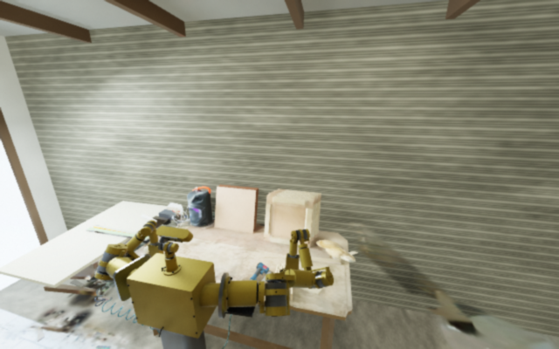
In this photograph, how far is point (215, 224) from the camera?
233.5 cm

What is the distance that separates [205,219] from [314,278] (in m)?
1.540

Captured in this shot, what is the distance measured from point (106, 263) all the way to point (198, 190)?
127.0 centimetres

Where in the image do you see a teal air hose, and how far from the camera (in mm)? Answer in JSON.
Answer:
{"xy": [106, 288], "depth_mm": 1897}

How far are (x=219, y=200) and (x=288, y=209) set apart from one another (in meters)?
0.783

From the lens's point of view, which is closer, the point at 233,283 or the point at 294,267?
the point at 233,283

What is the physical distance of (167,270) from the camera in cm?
92.5

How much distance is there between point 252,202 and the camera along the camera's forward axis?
2.230m

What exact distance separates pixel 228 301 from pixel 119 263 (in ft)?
1.992

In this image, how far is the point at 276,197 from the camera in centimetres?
205.1

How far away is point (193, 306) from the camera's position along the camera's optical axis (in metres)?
0.856

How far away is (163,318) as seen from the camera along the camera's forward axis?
91.9 cm

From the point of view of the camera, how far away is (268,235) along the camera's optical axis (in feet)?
6.850

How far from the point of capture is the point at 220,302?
85.6 centimetres

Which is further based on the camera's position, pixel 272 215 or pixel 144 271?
pixel 272 215

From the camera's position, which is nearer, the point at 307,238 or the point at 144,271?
the point at 144,271

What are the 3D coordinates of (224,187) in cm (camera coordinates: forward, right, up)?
(231.0, -58.7, -13.6)

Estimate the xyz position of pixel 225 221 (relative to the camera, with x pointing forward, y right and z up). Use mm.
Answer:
(2306, -576, -501)

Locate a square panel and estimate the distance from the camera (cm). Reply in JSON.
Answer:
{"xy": [237, 204], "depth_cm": 227.1}
